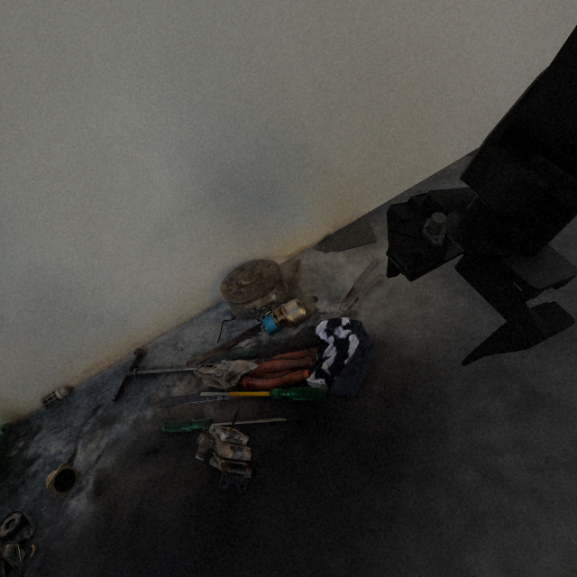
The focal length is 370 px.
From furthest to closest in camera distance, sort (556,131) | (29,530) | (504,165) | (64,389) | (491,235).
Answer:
(64,389)
(29,530)
(491,235)
(504,165)
(556,131)

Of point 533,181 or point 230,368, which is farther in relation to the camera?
point 230,368

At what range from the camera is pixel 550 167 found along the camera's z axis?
0.748 ft

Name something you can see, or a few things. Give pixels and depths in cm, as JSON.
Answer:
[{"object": "flat dark grey sheet", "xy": [363, 231], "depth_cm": 100.7}, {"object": "green screwdriver", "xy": [304, 394], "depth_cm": 63.0}, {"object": "long screwdriver", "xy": [171, 427], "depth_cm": 65.9}]

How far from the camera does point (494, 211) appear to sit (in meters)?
0.231

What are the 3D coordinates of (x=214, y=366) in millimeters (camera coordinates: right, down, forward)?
(-152, 159, 749)

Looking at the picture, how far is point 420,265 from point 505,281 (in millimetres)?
72

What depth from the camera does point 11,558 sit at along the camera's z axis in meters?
0.551

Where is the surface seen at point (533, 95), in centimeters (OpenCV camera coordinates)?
(13.8, -10.9, 20.7)

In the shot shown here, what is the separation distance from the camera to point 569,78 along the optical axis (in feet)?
0.628

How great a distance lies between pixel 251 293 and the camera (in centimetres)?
82.5

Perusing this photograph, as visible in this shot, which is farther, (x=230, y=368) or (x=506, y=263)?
(x=230, y=368)

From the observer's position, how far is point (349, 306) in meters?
0.789

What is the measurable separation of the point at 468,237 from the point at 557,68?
9.8 cm

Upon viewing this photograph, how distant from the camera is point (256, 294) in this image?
2.682 ft

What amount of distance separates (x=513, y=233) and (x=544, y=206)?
0.075 ft

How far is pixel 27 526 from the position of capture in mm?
587
